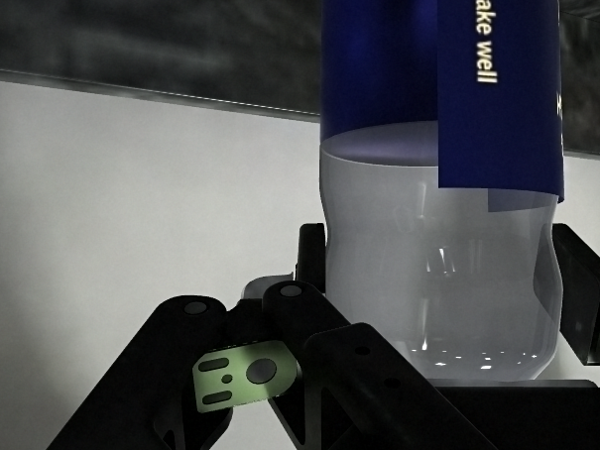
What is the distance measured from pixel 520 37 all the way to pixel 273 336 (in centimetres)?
8.8

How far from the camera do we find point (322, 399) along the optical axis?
9.9cm

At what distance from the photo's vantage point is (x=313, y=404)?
102mm

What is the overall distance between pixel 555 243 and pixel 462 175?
0.134 ft

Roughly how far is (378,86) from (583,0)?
0.333 meters

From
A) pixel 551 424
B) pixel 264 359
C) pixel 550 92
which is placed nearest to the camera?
pixel 551 424

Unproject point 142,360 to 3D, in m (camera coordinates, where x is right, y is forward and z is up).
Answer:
(-0.026, 0.101, -0.023)

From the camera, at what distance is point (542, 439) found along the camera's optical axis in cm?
8.5

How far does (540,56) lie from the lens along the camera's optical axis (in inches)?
5.42

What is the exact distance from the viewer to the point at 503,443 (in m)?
0.085

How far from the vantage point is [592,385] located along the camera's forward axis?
0.320 feet

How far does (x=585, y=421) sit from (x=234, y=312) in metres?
0.069

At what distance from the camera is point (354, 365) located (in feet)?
0.299

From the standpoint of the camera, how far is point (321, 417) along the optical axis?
0.328ft

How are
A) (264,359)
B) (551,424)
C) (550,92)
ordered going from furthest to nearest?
(550,92), (264,359), (551,424)

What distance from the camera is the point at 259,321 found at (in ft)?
0.401

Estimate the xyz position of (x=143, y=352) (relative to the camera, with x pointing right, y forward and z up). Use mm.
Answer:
(-27, 103, -22)

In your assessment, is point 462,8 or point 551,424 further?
point 462,8

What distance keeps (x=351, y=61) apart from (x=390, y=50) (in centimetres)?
1.1

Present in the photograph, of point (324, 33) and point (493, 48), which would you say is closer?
point (493, 48)

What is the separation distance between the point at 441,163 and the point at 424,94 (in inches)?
0.64

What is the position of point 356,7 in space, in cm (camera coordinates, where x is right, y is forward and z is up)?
(1.4, 14.4, 5.3)

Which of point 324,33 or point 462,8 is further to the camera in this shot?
point 324,33
